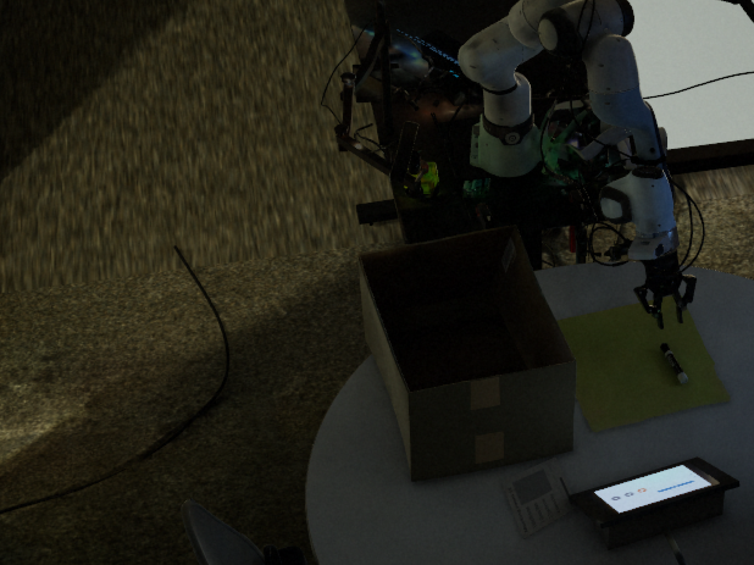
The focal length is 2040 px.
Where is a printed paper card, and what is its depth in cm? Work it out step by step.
Location: (525, 491)
Edge pixels: (512, 510), (568, 484)
Size in pixels = √((568 - 512)² + (510 - 484)²) = 62 px
Physical size ≈ 13.4 cm
Depth = focal length × physical size / size in pixels = 2040 × 13.4 / 62 = 440.9 cm
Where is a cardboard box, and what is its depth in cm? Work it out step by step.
Location: (444, 338)
Edge pixels: (448, 236), (494, 468)
Size in pixels = √((494 - 448)² + (468 - 236)²) = 237 px
Physical size ≈ 53.5 cm
Depth = focal length × physical size / size in pixels = 2040 × 53.5 / 237 = 460.5 cm
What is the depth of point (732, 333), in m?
4.569
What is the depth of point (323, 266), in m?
5.925
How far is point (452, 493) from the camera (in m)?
4.252
